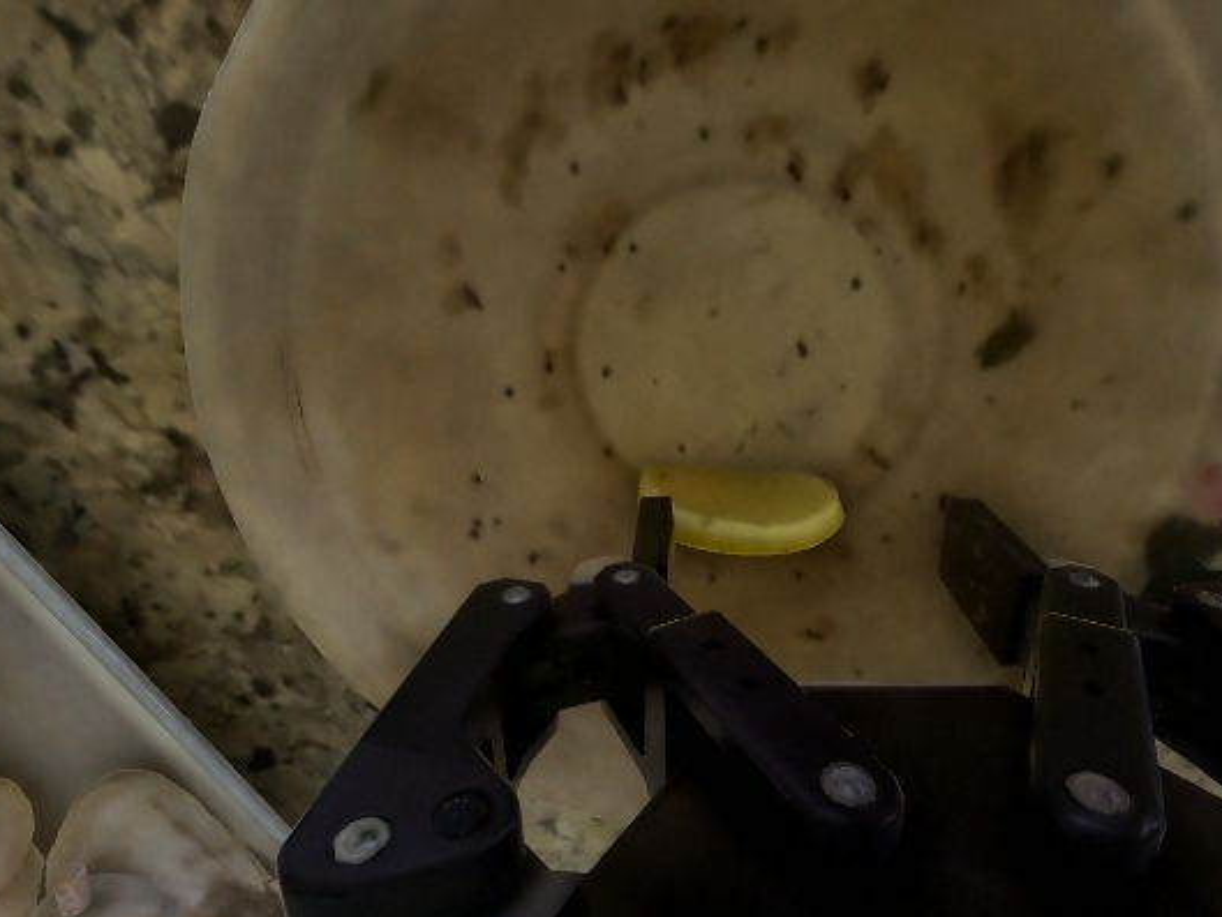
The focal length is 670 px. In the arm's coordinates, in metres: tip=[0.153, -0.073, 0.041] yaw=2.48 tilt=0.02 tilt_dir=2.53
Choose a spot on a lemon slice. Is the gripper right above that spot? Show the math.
Lemon slice: at (791, 513)
Where the gripper would land: (796, 514)
Gap right in the picture ≈ -0.001 m
Gap up in the picture ≈ 0.000 m
Picture right, in the arm's axes = (cos(yaw), sin(yaw)) = (cos(2.48), sin(2.48)) = (-0.789, 0.614)
Picture up, in the arm's axes = (-sin(yaw), cos(yaw)) = (-0.614, -0.789)
Move = gap right × picture right + gap up × picture up = -0.001 × (-0.789, 0.614) + 0.000 × (-0.614, -0.789) = (0.001, -0.001) m
Goal = tip + move = (0.153, -0.073) + (0.001, -0.001) = (0.154, -0.074) m
Length of the move = √(0.001² + (-0.001)²) = 0.001 m
Lined up (within 0.02 m)? 0.001 < 0.02, so yes
